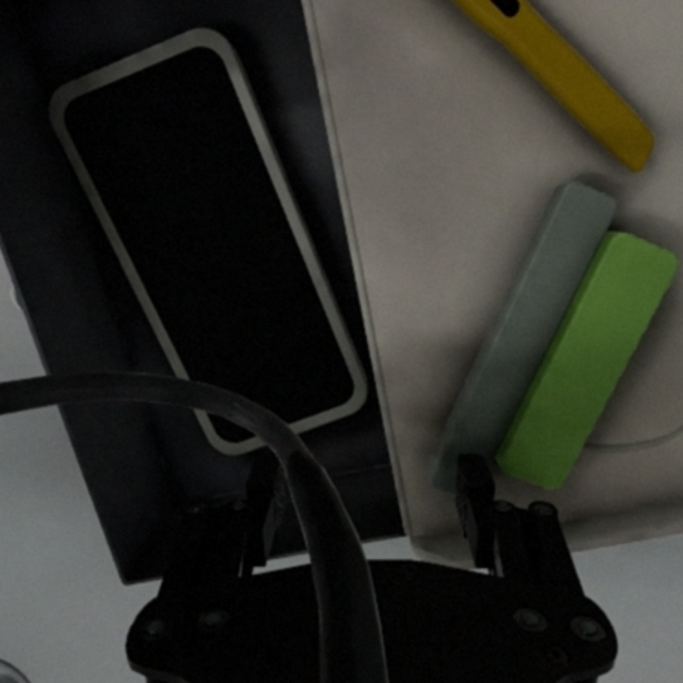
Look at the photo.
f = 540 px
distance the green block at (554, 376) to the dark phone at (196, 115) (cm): 16.3
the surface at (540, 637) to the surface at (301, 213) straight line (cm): 18.3
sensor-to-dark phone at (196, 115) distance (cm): 21.2
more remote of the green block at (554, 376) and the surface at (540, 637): green block at (554, 376)
